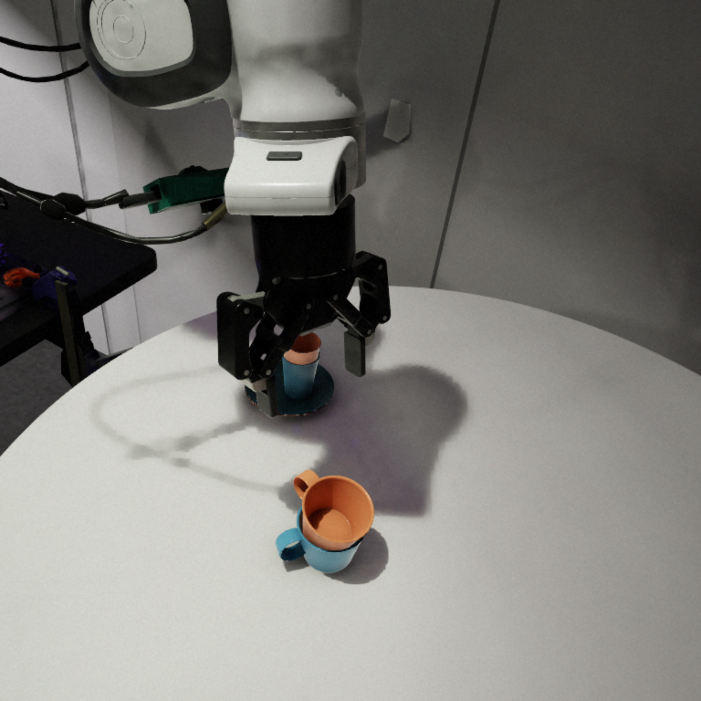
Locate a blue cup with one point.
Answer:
(303,376)

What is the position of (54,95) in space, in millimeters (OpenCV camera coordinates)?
(-876, -755, 1766)

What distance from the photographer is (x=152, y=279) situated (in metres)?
1.959

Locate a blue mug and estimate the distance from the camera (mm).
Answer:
(308, 550), 482 mm

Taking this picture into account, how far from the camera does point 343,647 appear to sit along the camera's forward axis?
1.479 ft

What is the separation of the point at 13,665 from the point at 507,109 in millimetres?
1073

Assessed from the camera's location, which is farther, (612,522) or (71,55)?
(71,55)

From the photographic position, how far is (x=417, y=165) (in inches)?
48.67

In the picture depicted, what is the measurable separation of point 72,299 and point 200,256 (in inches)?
41.39

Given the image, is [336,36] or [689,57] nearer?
[336,36]

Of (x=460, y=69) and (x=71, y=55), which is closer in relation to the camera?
(x=460, y=69)

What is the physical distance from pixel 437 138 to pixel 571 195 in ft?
0.937

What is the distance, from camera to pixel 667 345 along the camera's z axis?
44.02 inches

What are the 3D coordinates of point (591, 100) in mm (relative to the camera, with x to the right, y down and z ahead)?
(405, -419, 1002)

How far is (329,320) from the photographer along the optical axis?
0.468 metres

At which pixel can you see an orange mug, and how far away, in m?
(342, 509), 0.513 m

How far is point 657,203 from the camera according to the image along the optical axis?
40.04 inches

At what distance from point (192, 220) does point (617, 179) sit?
114.3 centimetres

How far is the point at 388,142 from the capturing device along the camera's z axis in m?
1.250

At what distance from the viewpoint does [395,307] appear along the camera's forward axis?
839mm
